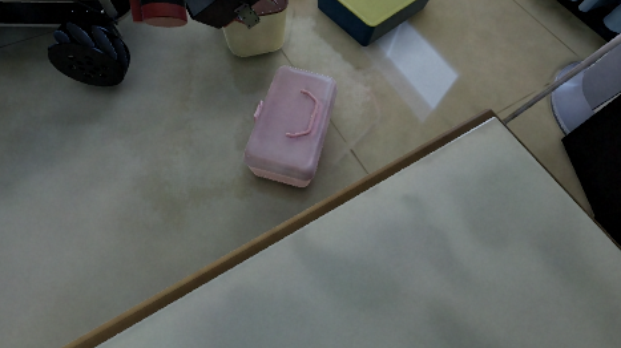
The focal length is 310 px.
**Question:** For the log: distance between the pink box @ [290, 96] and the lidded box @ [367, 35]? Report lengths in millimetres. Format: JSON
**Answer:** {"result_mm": 339}

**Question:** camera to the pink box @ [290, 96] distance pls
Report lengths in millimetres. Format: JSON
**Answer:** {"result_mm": 664}

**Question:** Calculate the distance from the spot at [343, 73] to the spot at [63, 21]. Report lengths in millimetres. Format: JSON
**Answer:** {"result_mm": 665}

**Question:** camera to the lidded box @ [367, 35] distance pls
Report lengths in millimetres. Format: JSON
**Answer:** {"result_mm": 832}

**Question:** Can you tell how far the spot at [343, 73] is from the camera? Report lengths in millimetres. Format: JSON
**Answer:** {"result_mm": 842}

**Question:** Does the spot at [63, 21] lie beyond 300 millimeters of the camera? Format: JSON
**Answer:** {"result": true}

